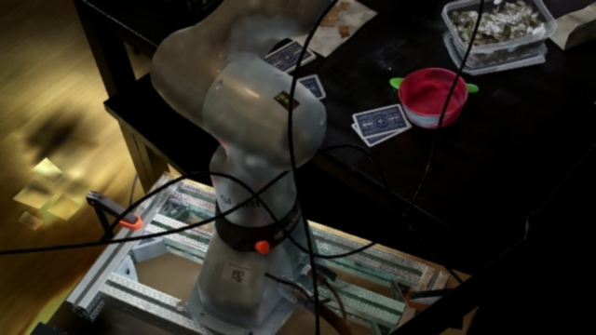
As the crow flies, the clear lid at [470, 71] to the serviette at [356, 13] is 1 foot.
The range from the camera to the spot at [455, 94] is 5 feet.
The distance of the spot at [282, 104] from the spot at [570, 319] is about 2 feet.
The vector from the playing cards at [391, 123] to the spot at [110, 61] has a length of 3 feet.
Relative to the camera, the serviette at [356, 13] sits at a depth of 6 feet.
